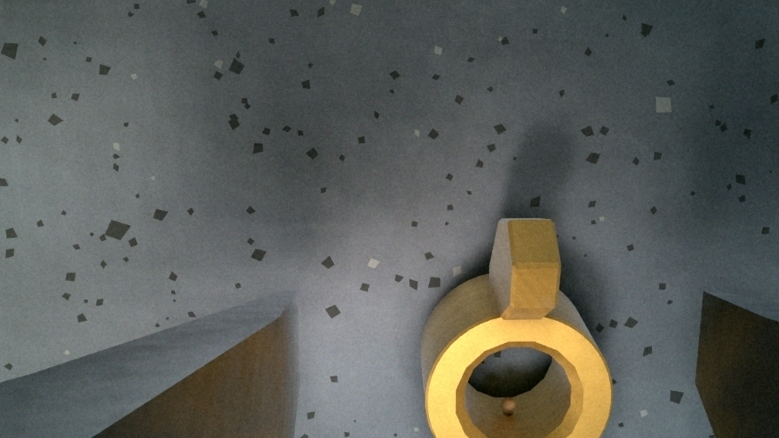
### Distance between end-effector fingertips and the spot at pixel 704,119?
4.4 cm

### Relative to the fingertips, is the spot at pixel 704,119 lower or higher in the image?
Higher

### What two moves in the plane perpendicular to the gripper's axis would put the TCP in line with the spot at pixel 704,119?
Right by 2.8 cm, then up by 2.0 cm

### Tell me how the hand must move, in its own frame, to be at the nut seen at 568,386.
Right by 1.0 cm, then down by 1.0 cm, then forward by 1.5 cm

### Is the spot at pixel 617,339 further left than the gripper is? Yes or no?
No

